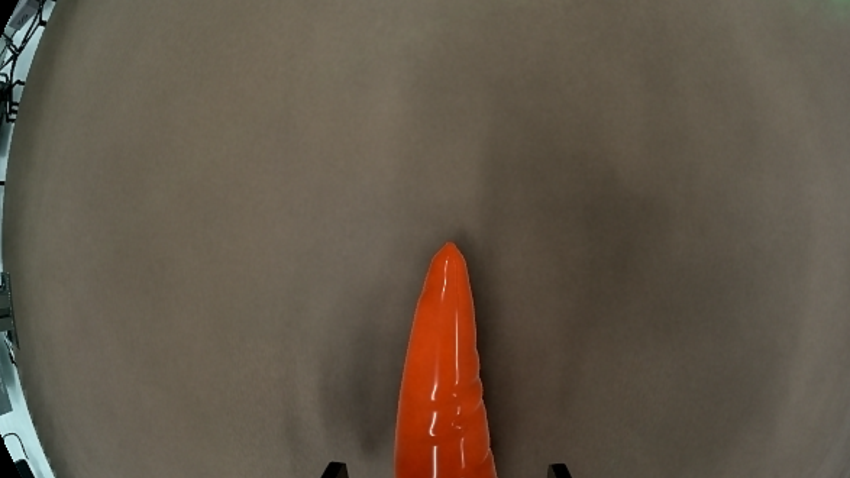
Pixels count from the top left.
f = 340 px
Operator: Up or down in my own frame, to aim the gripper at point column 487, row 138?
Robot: Up.
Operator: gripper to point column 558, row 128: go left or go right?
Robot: Right.
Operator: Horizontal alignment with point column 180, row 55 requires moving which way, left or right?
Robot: Left.
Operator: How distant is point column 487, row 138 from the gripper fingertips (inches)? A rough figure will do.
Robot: 5 in.
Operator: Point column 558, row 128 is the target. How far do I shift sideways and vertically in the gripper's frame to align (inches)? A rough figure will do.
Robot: Right by 2 in, up by 6 in.
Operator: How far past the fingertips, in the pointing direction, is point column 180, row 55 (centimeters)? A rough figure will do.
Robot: 1 cm.
